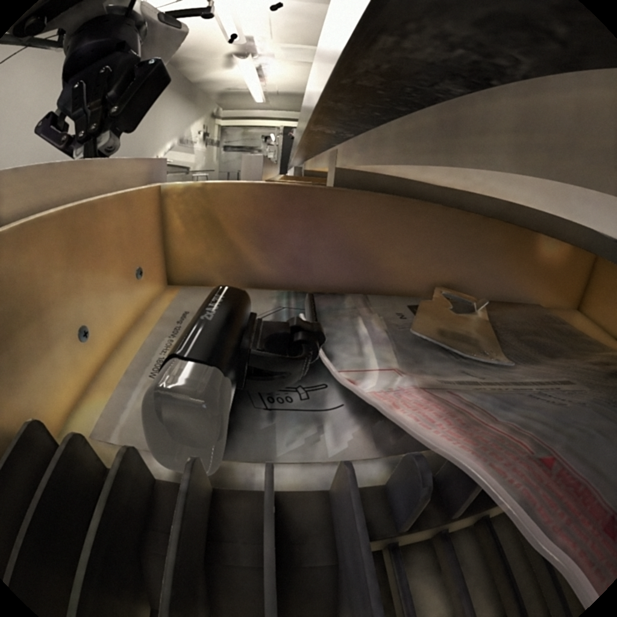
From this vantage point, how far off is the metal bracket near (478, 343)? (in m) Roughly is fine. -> 0.14m.
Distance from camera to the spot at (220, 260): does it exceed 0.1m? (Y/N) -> Y.
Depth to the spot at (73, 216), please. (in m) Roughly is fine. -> 0.09m.
